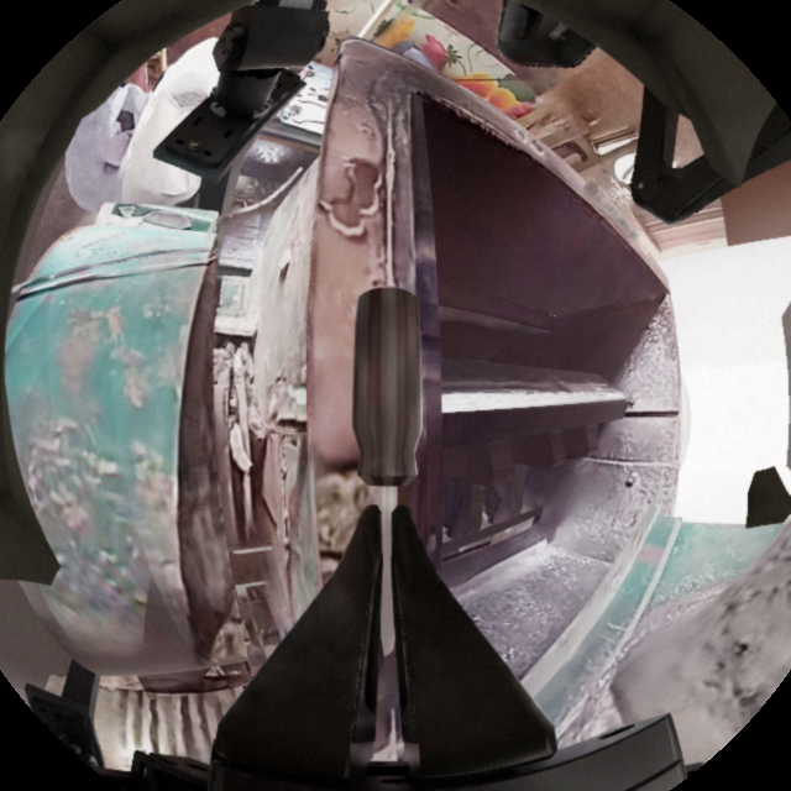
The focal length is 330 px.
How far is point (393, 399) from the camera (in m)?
0.089
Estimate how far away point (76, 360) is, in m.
0.125
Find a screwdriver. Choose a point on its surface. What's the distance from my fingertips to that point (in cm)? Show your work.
Where the fingertips would meet: pixel (386, 518), depth ≈ 9.8 cm
Screwdriver: pixel (388, 413), depth ≈ 8.9 cm
Ahead = object depth − fingertip depth = 8.9 − 9.8 = -0.9 cm
Right of the fingertips ≈ 0.1 cm
Down from the fingertips ≈ -3.3 cm
Straight-line distance = √(ahead² + right² + down²) = √((-0.9)² + 0.1² + (-3.3)²) = 3.4 cm
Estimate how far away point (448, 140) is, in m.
0.195
